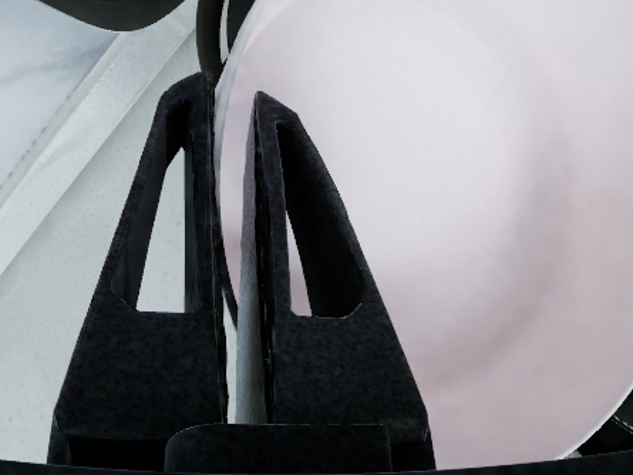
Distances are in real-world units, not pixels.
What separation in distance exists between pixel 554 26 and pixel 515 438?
9.5 centimetres

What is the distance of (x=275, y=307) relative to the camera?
8.1 cm

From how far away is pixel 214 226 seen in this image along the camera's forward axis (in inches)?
3.54

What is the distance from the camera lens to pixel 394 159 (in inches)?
6.77

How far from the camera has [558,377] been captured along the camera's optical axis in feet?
0.532

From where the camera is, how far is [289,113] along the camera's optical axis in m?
0.113

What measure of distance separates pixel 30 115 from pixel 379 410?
0.520 metres

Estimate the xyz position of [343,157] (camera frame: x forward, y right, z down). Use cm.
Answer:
(16.6, 0.6, -1.8)

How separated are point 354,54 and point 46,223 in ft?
1.548

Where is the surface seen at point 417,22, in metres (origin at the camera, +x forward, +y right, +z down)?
(0.173, 0.026, -0.052)

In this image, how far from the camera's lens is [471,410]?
0.161 meters

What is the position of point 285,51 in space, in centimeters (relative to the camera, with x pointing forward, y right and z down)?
(15.8, -0.6, -4.2)

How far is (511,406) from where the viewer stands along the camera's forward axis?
16.0 centimetres

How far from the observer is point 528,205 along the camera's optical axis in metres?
0.189

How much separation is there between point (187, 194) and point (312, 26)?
7.2cm

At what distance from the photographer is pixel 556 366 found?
165 millimetres
